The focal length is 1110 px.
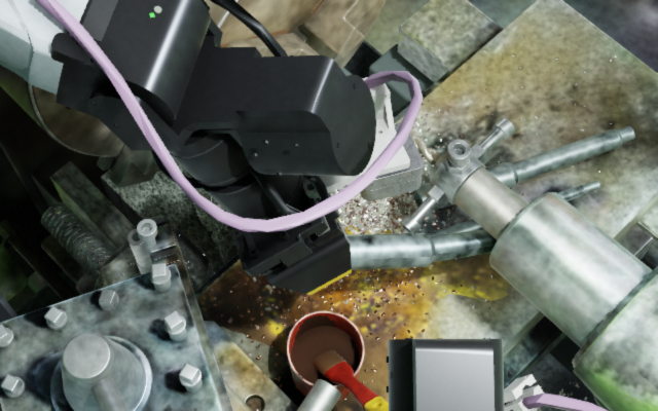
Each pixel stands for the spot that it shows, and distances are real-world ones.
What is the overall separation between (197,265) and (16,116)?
32.5 centimetres

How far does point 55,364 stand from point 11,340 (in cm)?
3.4

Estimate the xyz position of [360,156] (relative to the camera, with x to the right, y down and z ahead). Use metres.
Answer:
(0.018, -0.028, 0.627)

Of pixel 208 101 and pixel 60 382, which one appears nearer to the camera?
pixel 208 101

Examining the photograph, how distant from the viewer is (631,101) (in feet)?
3.324

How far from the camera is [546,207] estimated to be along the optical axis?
78.7 cm

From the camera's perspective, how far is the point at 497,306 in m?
0.928

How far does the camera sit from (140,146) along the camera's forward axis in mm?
622

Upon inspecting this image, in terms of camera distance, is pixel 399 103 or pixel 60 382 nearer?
pixel 60 382

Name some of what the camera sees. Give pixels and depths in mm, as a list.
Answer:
- lathe tailstock (546, 235): 775 mm
- tool post lever (113, 373): 683 mm

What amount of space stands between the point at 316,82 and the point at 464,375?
179 millimetres

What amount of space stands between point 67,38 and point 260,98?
0.346 ft

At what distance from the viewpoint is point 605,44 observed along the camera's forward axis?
1040 mm

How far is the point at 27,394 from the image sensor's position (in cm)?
73.5

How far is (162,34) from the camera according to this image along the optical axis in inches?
23.01

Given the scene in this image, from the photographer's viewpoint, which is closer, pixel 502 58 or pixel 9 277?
pixel 502 58

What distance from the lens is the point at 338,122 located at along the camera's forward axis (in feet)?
1.977

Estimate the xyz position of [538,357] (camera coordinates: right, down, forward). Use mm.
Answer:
(181, 131, 960)
